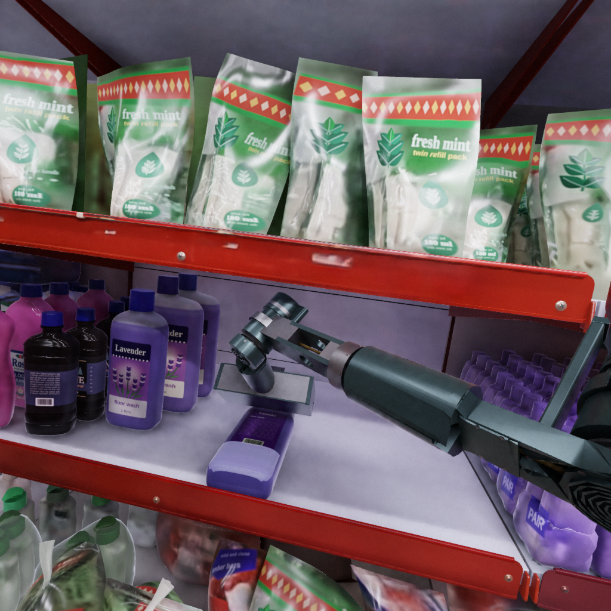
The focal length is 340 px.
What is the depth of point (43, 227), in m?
0.427
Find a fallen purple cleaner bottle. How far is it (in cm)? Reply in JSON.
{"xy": [238, 463], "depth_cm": 44.9}
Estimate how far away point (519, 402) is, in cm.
56.6
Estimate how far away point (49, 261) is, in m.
0.850
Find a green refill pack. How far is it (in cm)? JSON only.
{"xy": [152, 175], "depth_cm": 42.6}
